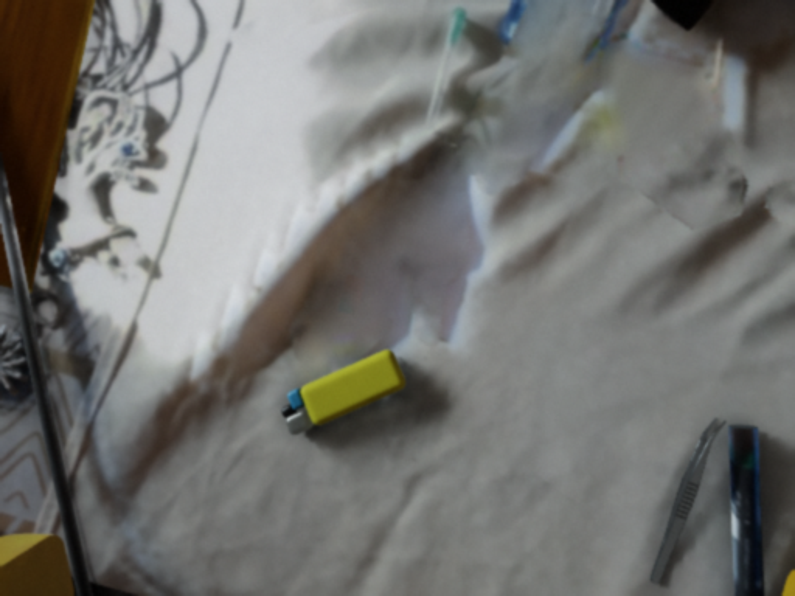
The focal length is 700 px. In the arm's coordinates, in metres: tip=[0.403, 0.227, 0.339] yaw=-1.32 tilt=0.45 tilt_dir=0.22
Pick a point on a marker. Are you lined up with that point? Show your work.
Marker: pixel (750, 508)
Going straight down, the gripper lands at: (411, 392)
Gap right in the image ≈ 0.162 m
Gap up in the image ≈ -0.048 m
Image right, in the arm's axes = (cos(yaw), sin(yaw)) = (cos(-1.32), sin(-1.32)) = (0.248, -0.969)
Image up, in the arm's axes = (-sin(yaw), cos(yaw)) = (0.969, 0.248)
Move = gap right × image right + gap up × image up = 0.162 × (0.248, -0.969) + (-0.048) × (0.969, 0.248) = (-0.006, -0.169) m
New position = tip + move = (0.403, 0.227) + (-0.006, -0.169) = (0.397, 0.058) m
Length of the move = √((-0.006)² + (-0.169)²) = 0.169 m
Lined up (within 0.02 m)? 0.169 ≥ 0.02, so no
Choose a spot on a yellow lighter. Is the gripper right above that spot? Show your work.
Yellow lighter: pixel (356, 385)
Going straight down, the gripper lands at: (411, 392)
Gap right in the image ≈ -0.026 m
Gap up in the image ≈ 0.004 m
Image right, in the arm's axes = (cos(yaw), sin(yaw)) = (cos(-1.32), sin(-1.32)) = (0.248, -0.969)
Image up, in the arm's axes = (-sin(yaw), cos(yaw)) = (0.969, 0.248)
Move = gap right × image right + gap up × image up = -0.026 × (0.248, -0.969) + 0.004 × (0.969, 0.248) = (-0.003, 0.026) m
New position = tip + move = (0.403, 0.227) + (-0.003, 0.026) = (0.400, 0.253) m
Length of the move = √((-0.003)² + 0.026²) = 0.026 m
Lined up (within 0.02 m)? 0.026 ≥ 0.02, so no
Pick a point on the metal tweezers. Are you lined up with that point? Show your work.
Metal tweezers: pixel (666, 544)
Going straight down, the gripper lands at: (411, 392)
Gap right in the image ≈ 0.127 m
Gap up in the image ≈ -0.069 m
Image right, in the arm's axes = (cos(yaw), sin(yaw)) = (cos(-1.32), sin(-1.32)) = (0.248, -0.969)
Image up, in the arm's axes = (-sin(yaw), cos(yaw)) = (0.969, 0.248)
Move = gap right × image right + gap up × image up = 0.127 × (0.248, -0.969) + (-0.069) × (0.969, 0.248) = (-0.035, -0.140) m
New position = tip + move = (0.403, 0.227) + (-0.035, -0.140) = (0.368, 0.087) m
Length of the move = √((-0.035)² + (-0.140)²) = 0.144 m
Lined up (within 0.02 m)? 0.144 ≥ 0.02, so no
